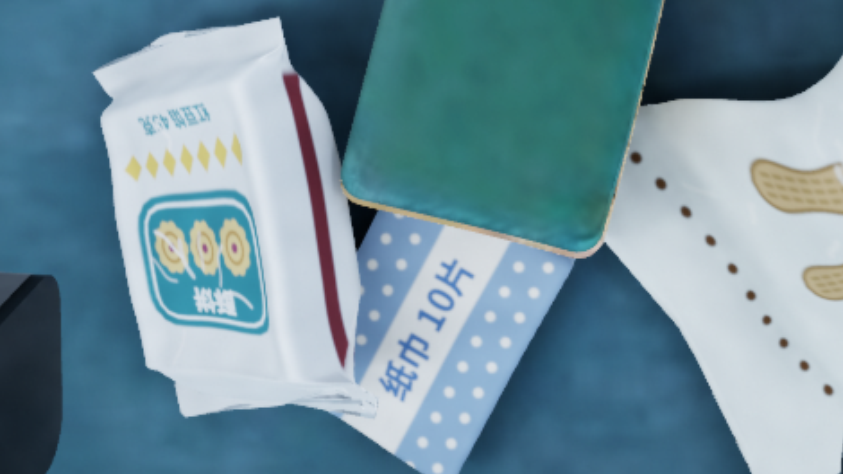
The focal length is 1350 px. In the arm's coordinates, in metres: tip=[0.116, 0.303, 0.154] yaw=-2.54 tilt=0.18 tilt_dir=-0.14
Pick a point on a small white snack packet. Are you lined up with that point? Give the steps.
Small white snack packet: at (266, 173)
Where the gripper would land: (593, 124)
Error right in the image ≈ -0.076 m
Error up in the image ≈ -0.017 m
Image right, in the arm's axes = (cos(yaw), sin(yaw)) = (cos(-2.54), sin(-2.54)) = (-0.824, -0.566)
Image up, in the arm's axes = (-sin(yaw), cos(yaw)) = (0.566, -0.824)
Move = error right × image right + error up × image up = -0.076 × (-0.824, -0.566) + (-0.017) × (0.566, -0.824) = (0.053, 0.057) m
Goal = tip + move = (0.116, 0.303) + (0.053, 0.057) = (0.169, 0.360) m
Distance to move = √(0.053² + 0.057²) = 0.078 m
Lined up (within 0.02 m)? 0.078 ≥ 0.02, so no
